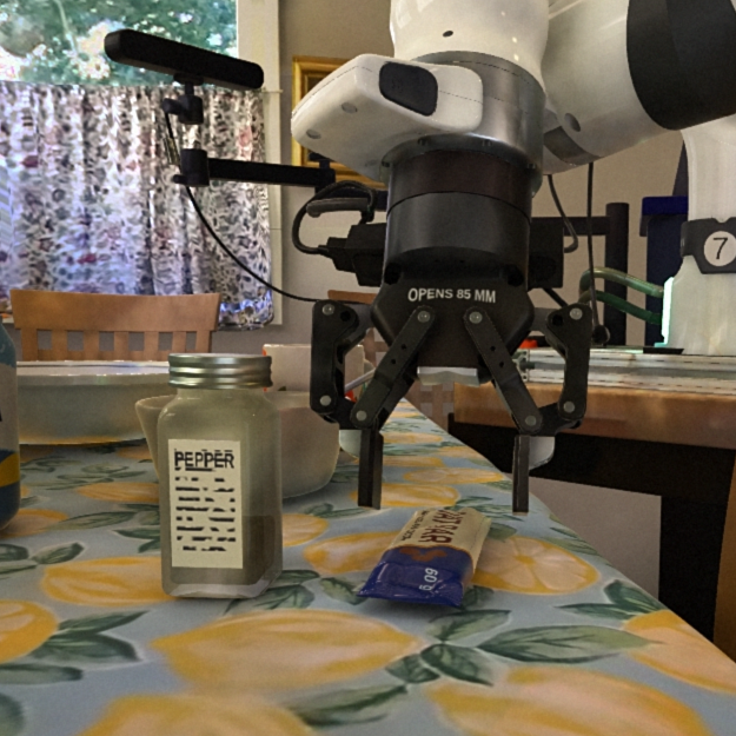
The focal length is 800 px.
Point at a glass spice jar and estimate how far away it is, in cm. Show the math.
Pixel: (218, 456)
Edge pixels: (218, 389), (221, 597)
Size in the image = √((221 − 218)² + (597 − 389)²) = 208 px
Real size ≈ 8.6 cm
Distance = focal length × real size / size in the image = 800 × 8.6 / 208 = 33.1 cm
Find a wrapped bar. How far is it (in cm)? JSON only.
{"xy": [435, 577], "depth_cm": 33.2}
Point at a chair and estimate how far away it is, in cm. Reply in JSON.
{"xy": [128, 307], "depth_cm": 178.7}
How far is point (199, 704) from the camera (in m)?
0.24
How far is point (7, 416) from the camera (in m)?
0.43
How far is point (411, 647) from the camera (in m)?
0.29
